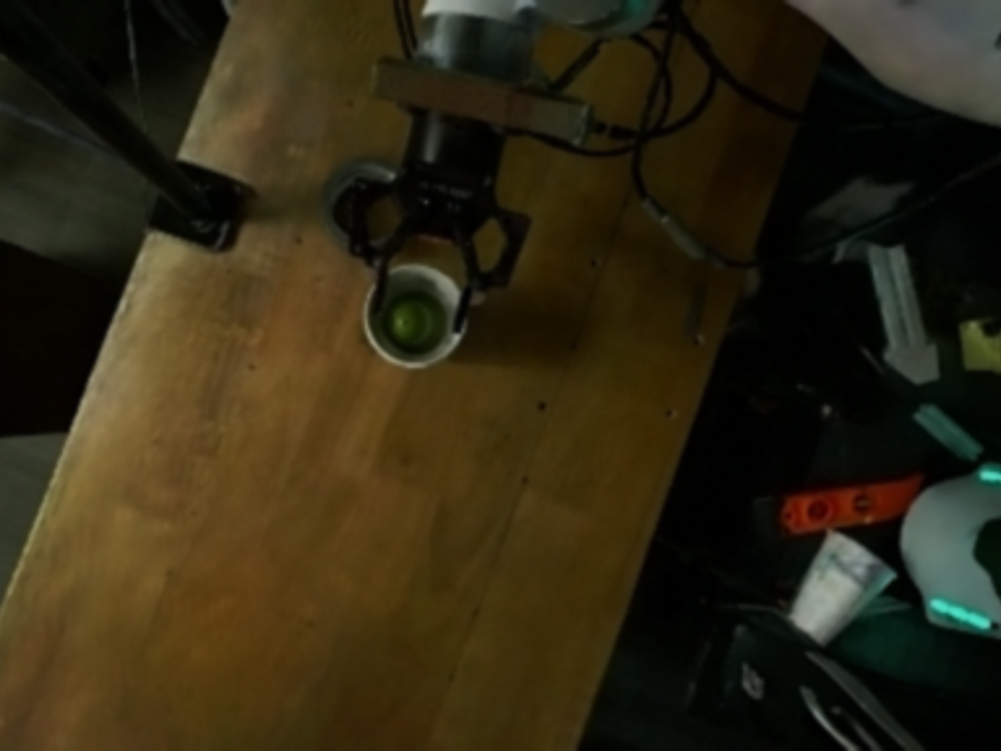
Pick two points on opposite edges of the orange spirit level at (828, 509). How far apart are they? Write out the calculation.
Real span: about 16.0 cm
Opposite edges: (777, 518), (917, 494)
Apparent span = sqrt((917 - 777)^2 + (518 - 494)^2) = 142 px
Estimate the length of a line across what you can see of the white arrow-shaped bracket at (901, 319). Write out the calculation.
Real span: about 15.9 cm
Opposite edges: (884, 250), (917, 382)
Apparent span = sqrt((917 - 884)^2 + (382 - 250)^2) = 136 px
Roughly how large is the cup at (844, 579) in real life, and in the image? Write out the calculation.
Real span: about 10.9 cm
Opposite edges: (808, 634), (865, 548)
Apparent span = sqrt((865 - 808)^2 + (634 - 548)^2) = 103 px
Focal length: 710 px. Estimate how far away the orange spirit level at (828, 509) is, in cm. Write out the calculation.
Distance = focal length * real span / apparent span = 710 * 16.0 / 142 = 80.0 cm
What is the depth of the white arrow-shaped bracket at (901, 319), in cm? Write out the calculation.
Distance = focal length * real span / apparent span = 710 * 15.9 / 136 = 83.0 cm
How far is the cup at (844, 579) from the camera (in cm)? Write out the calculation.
Distance = focal length * real span / apparent span = 710 * 10.9 / 103 = 75.1 cm
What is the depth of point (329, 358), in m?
0.733
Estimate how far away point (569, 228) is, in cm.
74.0
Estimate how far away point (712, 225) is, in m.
0.742
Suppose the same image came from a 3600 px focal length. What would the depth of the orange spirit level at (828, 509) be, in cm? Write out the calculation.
Distance = focal length * real span / apparent span = 3600 * 16.0 / 142 = 405.6 cm
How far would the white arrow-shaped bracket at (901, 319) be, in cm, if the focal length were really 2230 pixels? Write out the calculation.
Distance = focal length * real span / apparent span = 2230 * 15.9 / 136 = 260.7 cm
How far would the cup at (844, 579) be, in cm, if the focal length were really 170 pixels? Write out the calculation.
Distance = focal length * real span / apparent span = 170 * 10.9 / 103 = 18.0 cm
